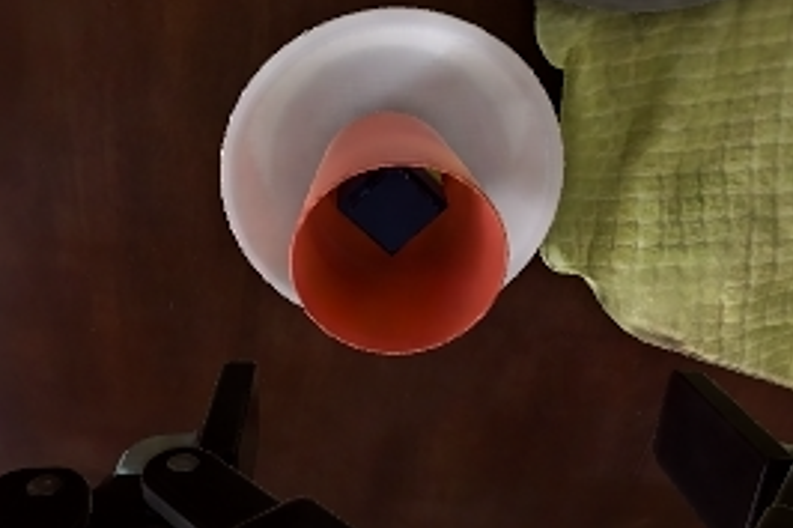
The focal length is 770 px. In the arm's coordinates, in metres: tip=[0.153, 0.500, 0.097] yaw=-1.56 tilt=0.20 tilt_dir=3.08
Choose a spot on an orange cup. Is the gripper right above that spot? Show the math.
Orange cup: at (353, 272)
Where the gripper would land: (396, 118)
Gap right in the image ≈ -0.017 m
Gap up in the image ≈ -0.053 m
Image right, in the arm's axes = (cos(yaw), sin(yaw)) = (cos(-1.56), sin(-1.56)) = (0.011, -1.000)
Image up, in the arm's axes = (-sin(yaw), cos(yaw)) = (1.000, 0.011)
Move = gap right × image right + gap up × image up = -0.017 × (0.011, -1.000) + (-0.053) × (1.000, 0.011) = (-0.053, 0.016) m
New position = tip + move = (0.153, 0.500) + (-0.053, 0.016) = (0.100, 0.516) m
Distance to move = √((-0.053)² + 0.016²) = 0.055 m
Lined up (within 0.02 m)? 0.055 ≥ 0.02, so no
